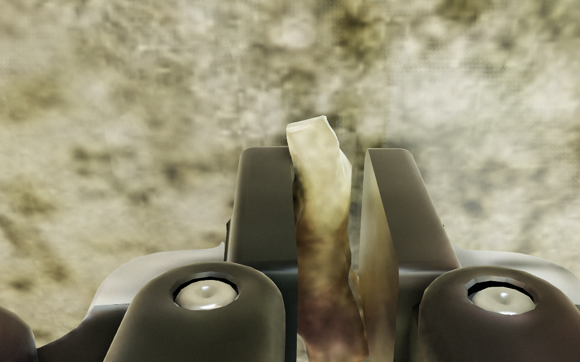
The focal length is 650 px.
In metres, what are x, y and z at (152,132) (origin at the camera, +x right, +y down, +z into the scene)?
(-0.022, -0.008, 0.103)

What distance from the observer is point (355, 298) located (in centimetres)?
9.4

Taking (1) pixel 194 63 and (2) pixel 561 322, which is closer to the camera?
(2) pixel 561 322

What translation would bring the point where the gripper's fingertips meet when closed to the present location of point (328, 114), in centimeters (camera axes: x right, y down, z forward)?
(0.0, -1.5, 0.5)

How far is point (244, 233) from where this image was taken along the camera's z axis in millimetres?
65

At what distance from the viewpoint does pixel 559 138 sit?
10.3 centimetres

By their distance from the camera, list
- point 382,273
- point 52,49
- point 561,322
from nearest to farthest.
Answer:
point 561,322
point 382,273
point 52,49

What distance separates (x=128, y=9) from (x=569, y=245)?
8.4 cm

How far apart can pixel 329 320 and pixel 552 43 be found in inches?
2.01

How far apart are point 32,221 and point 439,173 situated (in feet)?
0.229

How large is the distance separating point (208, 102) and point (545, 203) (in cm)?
5.9

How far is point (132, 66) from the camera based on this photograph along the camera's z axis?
0.096m

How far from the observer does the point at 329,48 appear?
0.095m

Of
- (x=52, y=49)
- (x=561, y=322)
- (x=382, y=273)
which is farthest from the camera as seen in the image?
(x=52, y=49)

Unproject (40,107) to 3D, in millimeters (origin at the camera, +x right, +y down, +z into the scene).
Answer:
(-38, -11, 100)

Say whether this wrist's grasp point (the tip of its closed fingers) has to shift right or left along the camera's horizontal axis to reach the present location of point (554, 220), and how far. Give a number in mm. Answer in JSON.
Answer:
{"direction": "right", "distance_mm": 40}

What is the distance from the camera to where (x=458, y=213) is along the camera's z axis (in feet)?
0.365

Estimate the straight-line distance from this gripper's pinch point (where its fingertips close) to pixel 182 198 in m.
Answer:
0.028

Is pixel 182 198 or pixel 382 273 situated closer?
pixel 382 273

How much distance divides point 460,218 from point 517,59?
1.16 inches

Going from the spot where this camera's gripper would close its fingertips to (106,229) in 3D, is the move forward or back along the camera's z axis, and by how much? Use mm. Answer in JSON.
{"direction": "forward", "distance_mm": 18}

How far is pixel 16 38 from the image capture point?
9.4 centimetres

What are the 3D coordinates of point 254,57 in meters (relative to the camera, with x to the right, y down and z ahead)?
(-0.005, -0.018, 0.095)

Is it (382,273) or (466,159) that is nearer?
(382,273)

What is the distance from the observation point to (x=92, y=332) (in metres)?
0.055

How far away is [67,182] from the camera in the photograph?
0.355 feet
